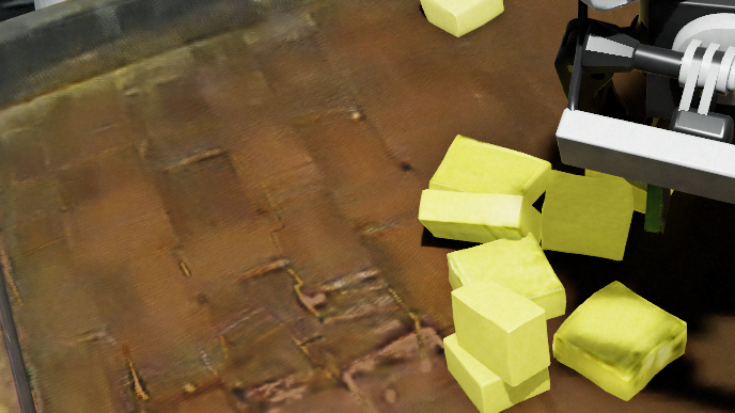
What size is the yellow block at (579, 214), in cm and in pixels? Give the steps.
Real size ≈ 4.4 cm
Edge pixels: (541, 208), (631, 222)
Size in pixels = √((631 − 541)² + (222 − 208)²) = 91 px
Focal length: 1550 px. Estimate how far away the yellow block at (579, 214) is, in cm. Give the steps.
Distance from the camera = focal length × real size ÷ size in pixels = 1550 × 4.4 ÷ 91 = 74.9 cm
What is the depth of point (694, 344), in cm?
69.8
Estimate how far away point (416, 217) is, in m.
0.793
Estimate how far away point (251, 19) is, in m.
0.960
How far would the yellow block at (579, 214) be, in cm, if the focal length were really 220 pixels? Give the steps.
Distance from the camera = focal length × real size ÷ size in pixels = 220 × 4.4 ÷ 91 = 10.6 cm
